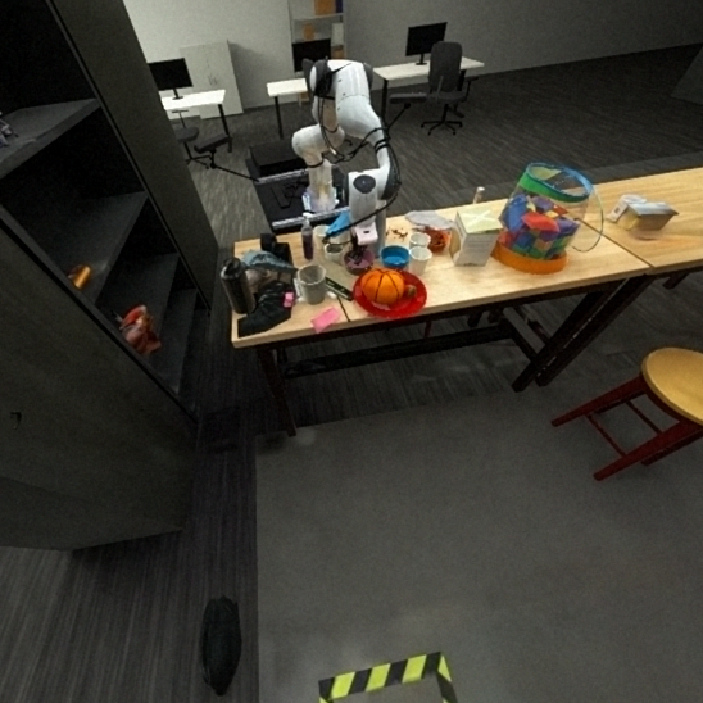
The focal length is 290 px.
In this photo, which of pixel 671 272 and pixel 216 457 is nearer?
pixel 671 272

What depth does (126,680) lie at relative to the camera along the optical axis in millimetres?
1278

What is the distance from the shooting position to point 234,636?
128.5 centimetres

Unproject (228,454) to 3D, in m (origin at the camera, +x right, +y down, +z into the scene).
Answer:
(-0.724, 0.558, 1.721)

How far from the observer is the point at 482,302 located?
1111mm

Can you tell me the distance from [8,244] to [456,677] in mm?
2072

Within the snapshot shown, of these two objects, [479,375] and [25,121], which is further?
[479,375]

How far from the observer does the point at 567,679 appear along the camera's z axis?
1415 millimetres

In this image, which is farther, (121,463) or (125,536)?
(125,536)

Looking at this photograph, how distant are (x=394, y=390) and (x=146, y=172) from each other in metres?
1.97

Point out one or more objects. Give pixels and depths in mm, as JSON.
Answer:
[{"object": "orange pumpkin", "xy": [391, 285], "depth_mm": 966}]

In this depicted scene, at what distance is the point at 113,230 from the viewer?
3.737 feet

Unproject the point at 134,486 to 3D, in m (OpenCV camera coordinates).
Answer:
(-0.850, 0.502, 1.125)

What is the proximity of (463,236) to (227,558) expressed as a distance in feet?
5.73

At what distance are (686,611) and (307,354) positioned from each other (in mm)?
1949

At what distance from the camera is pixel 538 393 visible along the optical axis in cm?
201.3

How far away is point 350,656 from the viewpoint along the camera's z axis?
1.38m

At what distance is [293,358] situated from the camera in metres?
2.07
